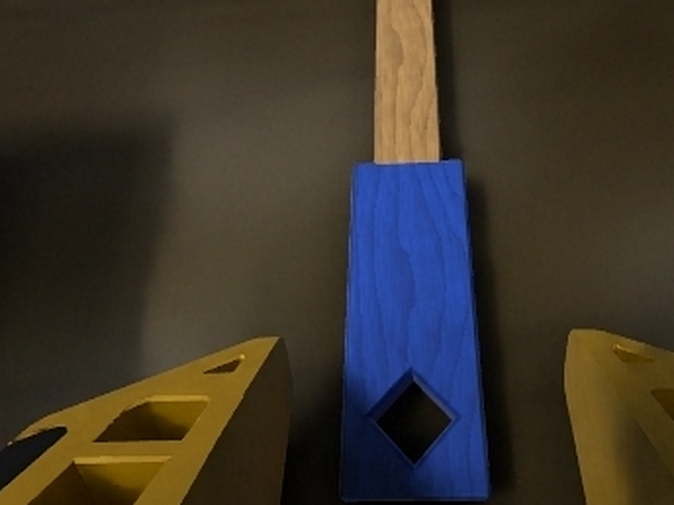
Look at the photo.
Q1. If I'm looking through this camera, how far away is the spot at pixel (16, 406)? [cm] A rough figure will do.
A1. Around 12 centimetres.

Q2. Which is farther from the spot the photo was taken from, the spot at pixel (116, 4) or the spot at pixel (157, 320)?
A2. The spot at pixel (116, 4).

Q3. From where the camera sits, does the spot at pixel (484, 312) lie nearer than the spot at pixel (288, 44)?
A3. Yes.

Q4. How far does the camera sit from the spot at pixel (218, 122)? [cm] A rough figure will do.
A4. Around 15 centimetres.

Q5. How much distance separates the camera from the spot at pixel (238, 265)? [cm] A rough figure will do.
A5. Around 13 centimetres.

